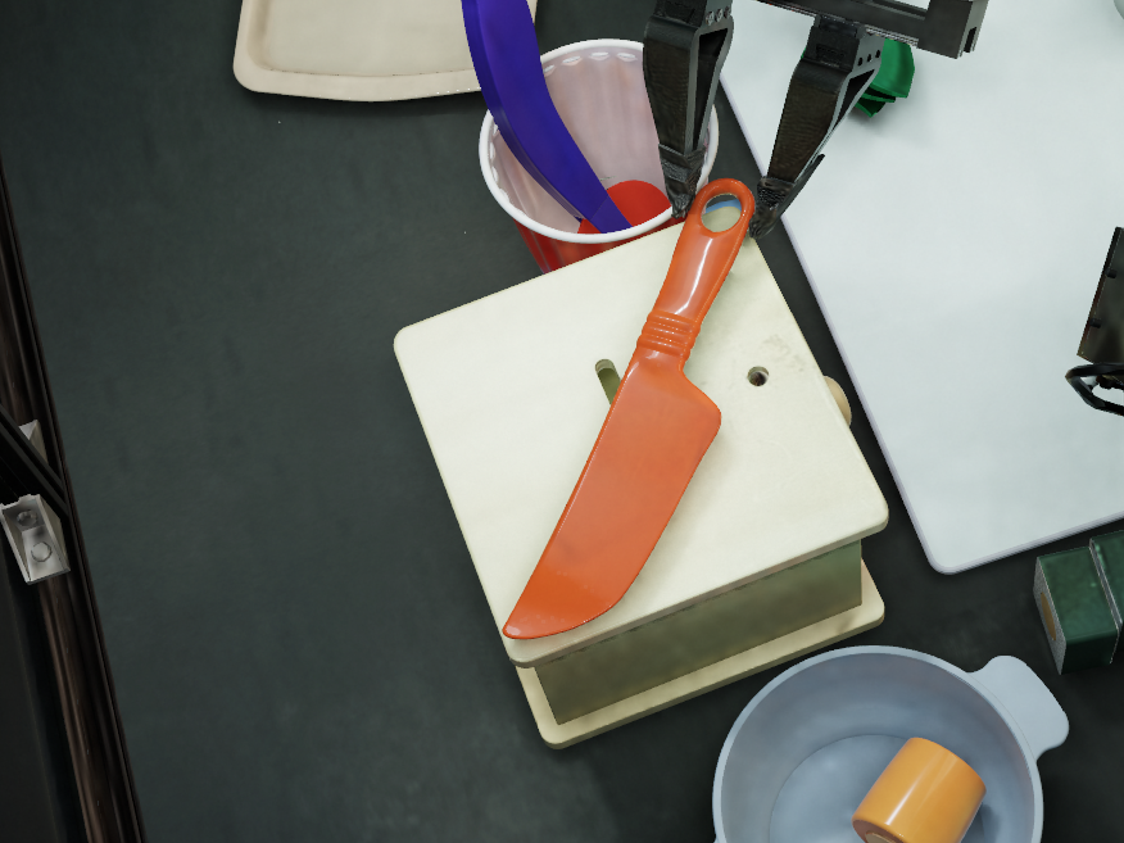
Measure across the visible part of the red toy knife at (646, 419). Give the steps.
True span: about 4.1 cm
Opposite edges: (612, 404), (709, 447)
Span in the image = sqrt((709 - 612)^2 + (447 - 404)^2) = 106 px
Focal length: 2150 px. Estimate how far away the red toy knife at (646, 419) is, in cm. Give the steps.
Distance from the camera = focal length * true span / span in the image = 2150 * 4.1 / 106 = 83.2 cm
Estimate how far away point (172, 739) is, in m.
0.907
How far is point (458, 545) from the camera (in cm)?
93.0
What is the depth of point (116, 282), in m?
1.027
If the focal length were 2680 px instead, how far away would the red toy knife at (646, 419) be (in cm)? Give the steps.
Distance from the camera = focal length * true span / span in the image = 2680 * 4.1 / 106 = 103.7 cm
